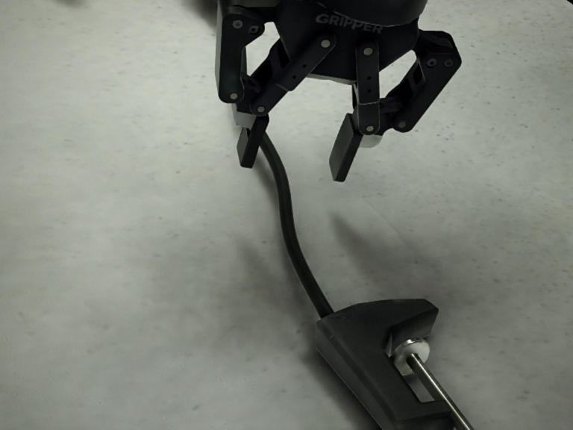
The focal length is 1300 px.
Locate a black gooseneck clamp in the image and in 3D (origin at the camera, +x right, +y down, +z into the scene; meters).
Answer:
(363, 349), at (0.040, 0.070, 0.679)

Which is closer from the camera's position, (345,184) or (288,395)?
(288,395)

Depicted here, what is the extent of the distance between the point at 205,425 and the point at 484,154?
0.281 metres

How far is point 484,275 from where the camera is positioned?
75.4 cm

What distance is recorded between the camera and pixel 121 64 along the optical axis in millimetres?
915

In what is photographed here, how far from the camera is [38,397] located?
0.685m

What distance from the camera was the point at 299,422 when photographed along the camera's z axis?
2.204 ft

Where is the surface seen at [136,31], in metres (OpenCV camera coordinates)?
(-0.109, -0.133, 0.946)

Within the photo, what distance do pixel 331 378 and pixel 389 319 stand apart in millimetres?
44

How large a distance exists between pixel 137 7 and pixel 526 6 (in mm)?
291

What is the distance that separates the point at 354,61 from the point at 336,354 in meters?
0.164

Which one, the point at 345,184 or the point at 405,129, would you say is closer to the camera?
the point at 405,129

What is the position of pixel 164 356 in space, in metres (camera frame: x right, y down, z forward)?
(-0.066, 0.077, 0.707)

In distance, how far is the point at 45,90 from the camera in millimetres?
891

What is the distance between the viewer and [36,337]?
0.717 metres

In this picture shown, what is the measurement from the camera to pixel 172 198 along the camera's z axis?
0.806m

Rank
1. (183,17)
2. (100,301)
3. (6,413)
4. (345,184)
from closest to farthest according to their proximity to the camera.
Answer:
(6,413), (100,301), (345,184), (183,17)

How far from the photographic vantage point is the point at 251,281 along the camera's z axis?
2.461 feet
